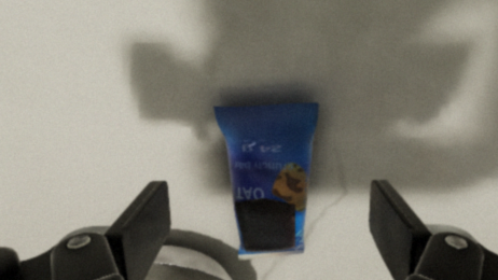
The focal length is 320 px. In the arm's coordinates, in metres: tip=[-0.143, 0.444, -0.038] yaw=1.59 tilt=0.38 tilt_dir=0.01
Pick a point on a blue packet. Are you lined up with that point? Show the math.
Blue packet: pixel (284, 131)
Going straight down, the gripper lands at: (271, 137)
Error right in the picture ≈ 0.006 m
Error up in the picture ≈ 0.003 m
Picture right, in the arm's axes = (cos(yaw), sin(yaw)) = (cos(1.59), sin(1.59)) = (-0.019, 1.000)
Picture up, in the arm's axes = (-sin(yaw), cos(yaw)) = (-1.000, -0.019)
Move = error right × picture right + error up × picture up = 0.006 × (-0.019, 1.000) + 0.003 × (-1.000, -0.019) = (-0.003, 0.006) m
New position = tip + move = (-0.143, 0.444) + (-0.003, 0.006) = (-0.146, 0.450) m
Distance to move = √((-0.003)² + 0.006²) = 0.007 m
Lined up (within 0.02 m)? 0.007 < 0.02, so yes
